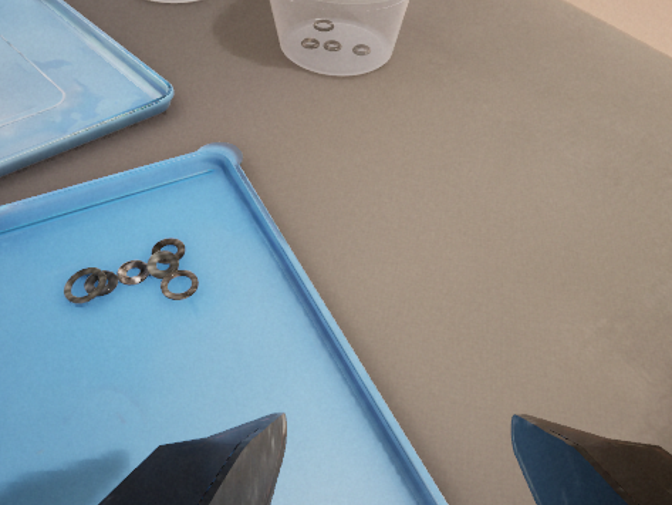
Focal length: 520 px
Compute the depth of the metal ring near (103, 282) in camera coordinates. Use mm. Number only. 252
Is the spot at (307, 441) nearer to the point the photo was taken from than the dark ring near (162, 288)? Yes.
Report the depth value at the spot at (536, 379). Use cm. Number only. 23.6
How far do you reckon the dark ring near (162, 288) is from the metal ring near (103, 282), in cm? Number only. 2.6
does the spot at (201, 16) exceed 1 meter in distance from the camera No.
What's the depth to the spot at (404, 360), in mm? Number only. 241
